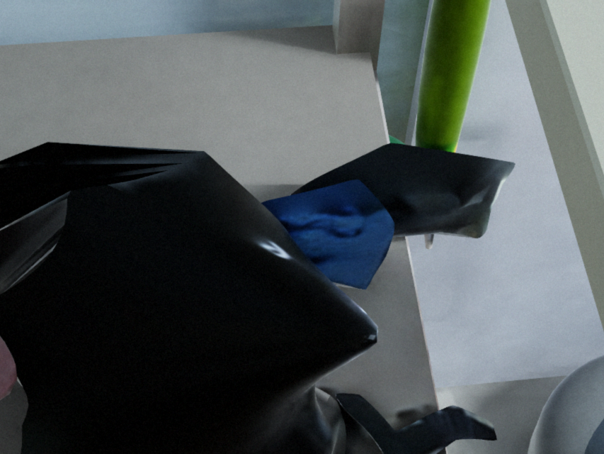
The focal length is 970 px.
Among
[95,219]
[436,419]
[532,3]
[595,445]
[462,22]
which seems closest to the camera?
[532,3]

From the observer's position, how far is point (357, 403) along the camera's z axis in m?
0.819

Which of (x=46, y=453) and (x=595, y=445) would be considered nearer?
(x=595, y=445)

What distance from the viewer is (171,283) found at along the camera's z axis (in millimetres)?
650

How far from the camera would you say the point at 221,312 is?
2.097 feet

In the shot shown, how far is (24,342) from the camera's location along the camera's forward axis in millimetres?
638

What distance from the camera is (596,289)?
356 millimetres

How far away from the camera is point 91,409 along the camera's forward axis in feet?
2.077

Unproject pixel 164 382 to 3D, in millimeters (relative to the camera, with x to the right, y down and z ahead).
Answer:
(-89, 101, 631)

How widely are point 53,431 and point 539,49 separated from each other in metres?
0.407

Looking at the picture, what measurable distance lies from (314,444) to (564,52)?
417 millimetres

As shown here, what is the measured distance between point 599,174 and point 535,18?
0.087m

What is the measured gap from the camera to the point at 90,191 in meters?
0.688

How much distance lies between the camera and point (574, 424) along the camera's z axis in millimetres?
1647

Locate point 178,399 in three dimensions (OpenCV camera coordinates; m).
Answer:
(-0.081, 0.113, 0.634)

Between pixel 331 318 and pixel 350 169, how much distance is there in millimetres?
245

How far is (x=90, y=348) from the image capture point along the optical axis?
635 millimetres

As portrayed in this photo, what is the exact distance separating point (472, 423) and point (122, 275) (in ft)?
1.136

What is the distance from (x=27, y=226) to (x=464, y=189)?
15.43 inches

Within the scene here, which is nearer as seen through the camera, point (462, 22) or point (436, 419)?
point (436, 419)

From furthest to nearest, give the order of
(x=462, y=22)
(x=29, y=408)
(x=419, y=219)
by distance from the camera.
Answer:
(x=462, y=22), (x=419, y=219), (x=29, y=408)

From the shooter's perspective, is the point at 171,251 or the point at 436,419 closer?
the point at 171,251

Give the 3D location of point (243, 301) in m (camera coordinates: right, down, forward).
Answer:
(-0.039, 0.049, 0.643)
